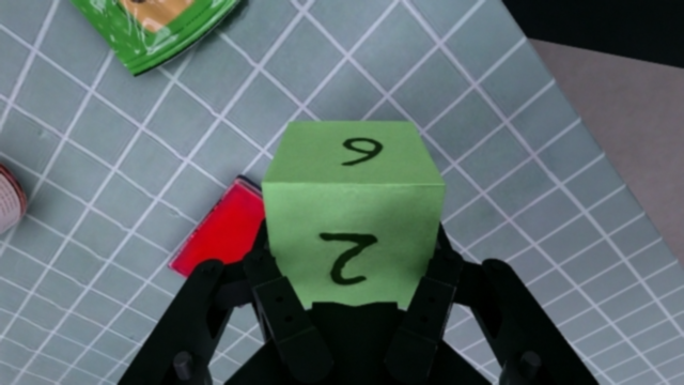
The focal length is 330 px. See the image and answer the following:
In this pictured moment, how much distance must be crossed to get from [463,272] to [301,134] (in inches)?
3.94

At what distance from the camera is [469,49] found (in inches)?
8.78

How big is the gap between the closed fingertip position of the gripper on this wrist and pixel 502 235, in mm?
187

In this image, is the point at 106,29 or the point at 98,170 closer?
the point at 106,29

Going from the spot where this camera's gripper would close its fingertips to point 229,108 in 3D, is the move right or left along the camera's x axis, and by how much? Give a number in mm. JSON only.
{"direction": "left", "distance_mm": 87}

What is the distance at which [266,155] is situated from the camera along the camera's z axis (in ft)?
0.853

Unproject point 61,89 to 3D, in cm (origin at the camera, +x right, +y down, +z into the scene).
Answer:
(-19.7, -7.2, 23.3)

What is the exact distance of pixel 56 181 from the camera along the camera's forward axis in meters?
0.269

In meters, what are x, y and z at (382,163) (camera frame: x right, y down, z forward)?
(0.017, -0.013, 0.142)

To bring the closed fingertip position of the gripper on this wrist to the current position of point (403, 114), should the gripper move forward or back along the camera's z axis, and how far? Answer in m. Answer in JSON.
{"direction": "forward", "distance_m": 0.062}

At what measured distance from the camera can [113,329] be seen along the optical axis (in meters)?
0.361

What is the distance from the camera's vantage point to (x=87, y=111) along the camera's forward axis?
0.241m

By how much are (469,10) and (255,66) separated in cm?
14.4

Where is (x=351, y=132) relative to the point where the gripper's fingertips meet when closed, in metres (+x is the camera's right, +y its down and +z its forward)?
(0.000, -0.047, -0.010)

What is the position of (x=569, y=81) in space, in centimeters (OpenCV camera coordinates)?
(64.7, -31.5, 94.6)

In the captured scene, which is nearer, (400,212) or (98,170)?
(400,212)

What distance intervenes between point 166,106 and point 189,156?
0.040 meters

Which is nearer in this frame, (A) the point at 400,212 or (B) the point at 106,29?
(A) the point at 400,212

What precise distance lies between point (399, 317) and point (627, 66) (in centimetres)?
119.3

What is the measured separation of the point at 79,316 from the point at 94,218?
5.43 inches

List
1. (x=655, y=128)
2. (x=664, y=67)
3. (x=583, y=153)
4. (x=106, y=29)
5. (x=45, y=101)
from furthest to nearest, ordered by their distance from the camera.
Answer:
(x=655, y=128) > (x=664, y=67) > (x=583, y=153) > (x=45, y=101) > (x=106, y=29)

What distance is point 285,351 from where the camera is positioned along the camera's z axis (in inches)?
3.71

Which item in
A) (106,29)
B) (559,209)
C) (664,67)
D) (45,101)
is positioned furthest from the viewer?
(664,67)

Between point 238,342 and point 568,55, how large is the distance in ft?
3.483

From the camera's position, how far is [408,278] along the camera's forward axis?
15.2 cm

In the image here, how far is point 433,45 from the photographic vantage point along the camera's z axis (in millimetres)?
221

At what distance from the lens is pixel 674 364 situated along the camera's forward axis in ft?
1.320
